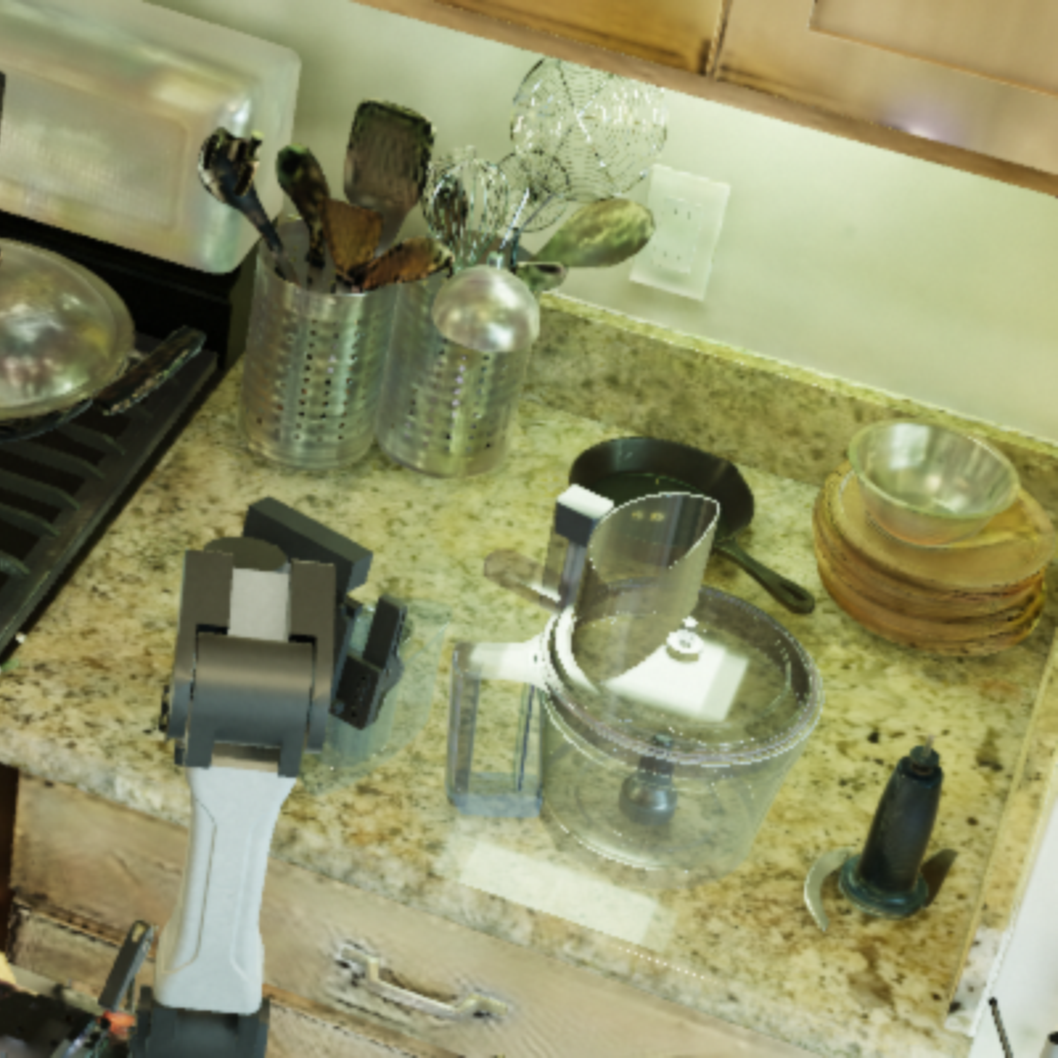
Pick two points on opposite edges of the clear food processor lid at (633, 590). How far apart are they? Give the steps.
Real size ≈ 22.9 cm
Opposite edges: (568, 487), (739, 758)
Apparent size = √((739 - 568)² + (758 - 487)²) = 320 px
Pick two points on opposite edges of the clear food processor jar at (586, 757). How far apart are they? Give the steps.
Real size ≈ 24.1 cm
Opposite edges: (447, 739), (782, 784)
Apparent size = √((782 - 447)² + (784 - 739)²) = 338 px
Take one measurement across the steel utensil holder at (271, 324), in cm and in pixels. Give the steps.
Real size ≈ 11.9 cm
Opposite edges: (246, 336), (385, 359)
Apparent size = √((385 - 246)² + (359 - 336)²) = 141 px
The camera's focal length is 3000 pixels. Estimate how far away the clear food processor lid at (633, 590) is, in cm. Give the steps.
Depth = focal length · real size / apparent size = 3000 · 22.9 / 320 = 214.7 cm
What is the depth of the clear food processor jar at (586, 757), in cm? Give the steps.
Depth = focal length · real size / apparent size = 3000 · 24.1 / 338 = 213.9 cm
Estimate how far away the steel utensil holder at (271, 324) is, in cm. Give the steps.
Depth = focal length · real size / apparent size = 3000 · 11.9 / 141 = 253.2 cm
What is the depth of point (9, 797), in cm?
233.0
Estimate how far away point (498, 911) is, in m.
2.158
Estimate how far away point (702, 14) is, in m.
2.099
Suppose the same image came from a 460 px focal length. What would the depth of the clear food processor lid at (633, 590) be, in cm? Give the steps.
Depth = focal length · real size / apparent size = 460 · 22.9 / 320 = 32.9 cm
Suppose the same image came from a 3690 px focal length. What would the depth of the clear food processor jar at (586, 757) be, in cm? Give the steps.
Depth = focal length · real size / apparent size = 3690 · 24.1 / 338 = 263.1 cm
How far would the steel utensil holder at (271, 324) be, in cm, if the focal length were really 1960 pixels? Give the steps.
Depth = focal length · real size / apparent size = 1960 · 11.9 / 141 = 165.4 cm
